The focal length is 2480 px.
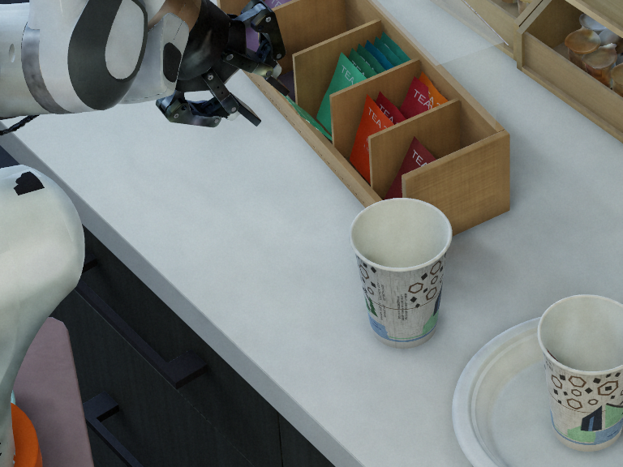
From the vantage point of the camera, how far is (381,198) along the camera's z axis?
2311mm

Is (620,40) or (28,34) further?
(620,40)

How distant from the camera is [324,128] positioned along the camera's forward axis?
238.9cm

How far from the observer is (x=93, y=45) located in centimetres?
201.6

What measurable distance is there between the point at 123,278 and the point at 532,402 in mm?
478

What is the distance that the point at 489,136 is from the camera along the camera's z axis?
2.234m

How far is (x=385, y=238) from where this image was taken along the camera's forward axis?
7.151ft

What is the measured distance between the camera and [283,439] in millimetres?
2263

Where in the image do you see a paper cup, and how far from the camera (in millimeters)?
(406, 285), 2116 millimeters

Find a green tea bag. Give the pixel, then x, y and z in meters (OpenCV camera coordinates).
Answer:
(318, 126), at (0.007, -0.102, 2.358)

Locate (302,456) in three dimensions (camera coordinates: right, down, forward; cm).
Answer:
(-0.8, 20.2, 224.5)

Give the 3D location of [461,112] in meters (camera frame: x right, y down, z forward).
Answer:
(0.138, -0.112, 2.292)

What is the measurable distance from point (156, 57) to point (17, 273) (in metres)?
0.522

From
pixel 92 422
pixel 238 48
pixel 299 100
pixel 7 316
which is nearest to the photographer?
pixel 7 316

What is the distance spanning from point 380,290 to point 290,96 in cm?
35.0

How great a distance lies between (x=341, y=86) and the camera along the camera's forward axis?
2.363 meters

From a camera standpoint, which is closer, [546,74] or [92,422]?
[546,74]

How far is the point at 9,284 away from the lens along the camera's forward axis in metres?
1.627

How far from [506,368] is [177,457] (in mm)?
501
